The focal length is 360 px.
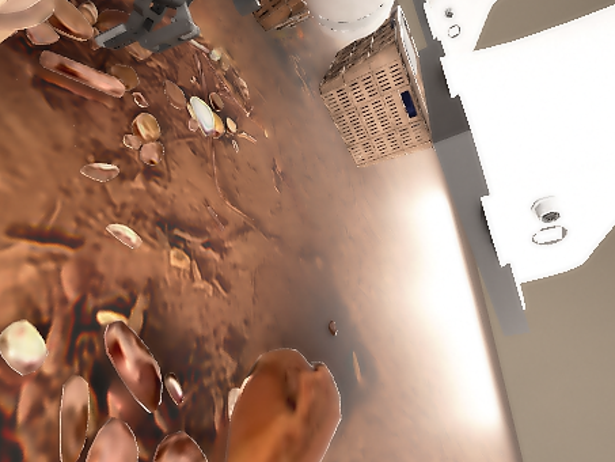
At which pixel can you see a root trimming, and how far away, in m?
(80, 27), 0.413 m

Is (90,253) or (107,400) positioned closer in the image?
(107,400)

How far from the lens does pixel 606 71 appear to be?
198mm

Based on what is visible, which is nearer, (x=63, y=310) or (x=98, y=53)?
(x=63, y=310)

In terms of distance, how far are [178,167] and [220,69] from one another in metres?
0.257

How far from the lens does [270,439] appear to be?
434 mm

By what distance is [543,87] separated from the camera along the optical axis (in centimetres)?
21.0

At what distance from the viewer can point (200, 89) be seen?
587mm

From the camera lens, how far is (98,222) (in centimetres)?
37.7

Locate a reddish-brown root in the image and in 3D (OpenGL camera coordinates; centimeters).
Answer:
(293, 398), at (-1.8, -22.9, -48.9)

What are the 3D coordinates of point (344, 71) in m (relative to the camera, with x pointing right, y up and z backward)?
(0.111, 0.474, -1.075)

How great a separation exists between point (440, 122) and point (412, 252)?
4.761 ft

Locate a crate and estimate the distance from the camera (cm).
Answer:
[376,56], 99.3 cm

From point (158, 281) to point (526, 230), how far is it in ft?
1.218

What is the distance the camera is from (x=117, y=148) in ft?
1.385

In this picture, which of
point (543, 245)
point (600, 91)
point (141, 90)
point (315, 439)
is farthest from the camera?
point (315, 439)

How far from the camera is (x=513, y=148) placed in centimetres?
21.3

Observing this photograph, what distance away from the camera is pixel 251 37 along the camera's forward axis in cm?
79.9

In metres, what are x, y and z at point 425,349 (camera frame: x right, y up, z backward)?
(0.451, -0.453, -1.340)

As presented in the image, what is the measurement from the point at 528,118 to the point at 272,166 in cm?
54.9
